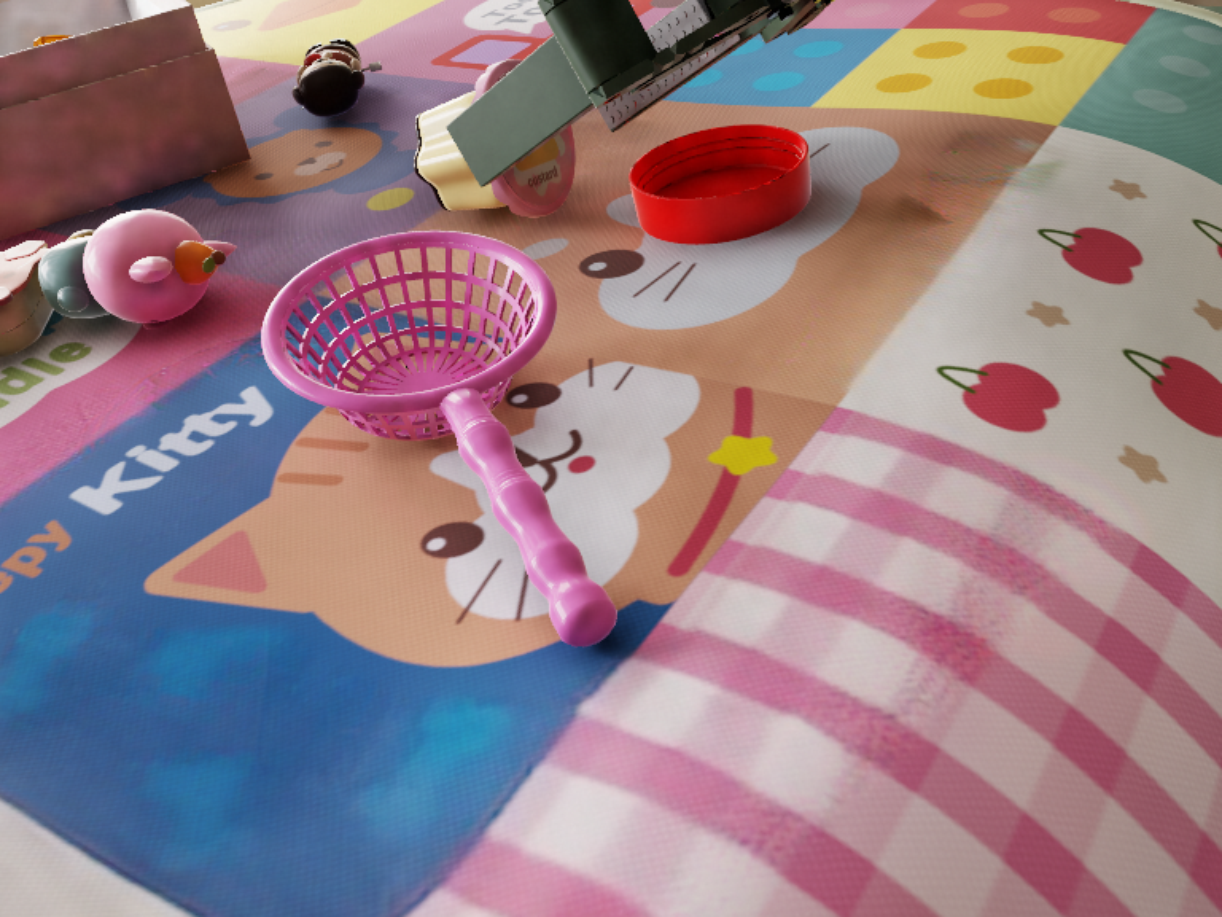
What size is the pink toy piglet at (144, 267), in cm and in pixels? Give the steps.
Real size ≈ 6.0 cm
Endpoints: (44, 253), (209, 277)
Apparent size = √((209 − 44)² + (277 − 253)²) = 167 px
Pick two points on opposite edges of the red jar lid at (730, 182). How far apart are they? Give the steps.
Real size ≈ 6.2 cm
Endpoints: (635, 202), (809, 167)
Apparent size = √((809 − 635)² + (202 − 167)²) = 177 px
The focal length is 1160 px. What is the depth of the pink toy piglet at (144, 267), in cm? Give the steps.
Distance = focal length × real size / apparent size = 1160 × 6.0 / 167 = 41.7 cm
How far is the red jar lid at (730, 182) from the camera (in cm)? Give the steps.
Distance = focal length × real size / apparent size = 1160 × 6.2 / 177 = 40.6 cm
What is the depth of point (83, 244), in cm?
40.3
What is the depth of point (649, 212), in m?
0.41
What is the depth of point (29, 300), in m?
0.41
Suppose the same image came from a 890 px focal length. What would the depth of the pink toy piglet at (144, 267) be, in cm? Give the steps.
Distance = focal length × real size / apparent size = 890 × 6.0 / 167 = 32.0 cm
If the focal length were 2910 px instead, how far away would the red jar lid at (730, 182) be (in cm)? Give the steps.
Distance = focal length × real size / apparent size = 2910 × 6.2 / 177 = 101.9 cm
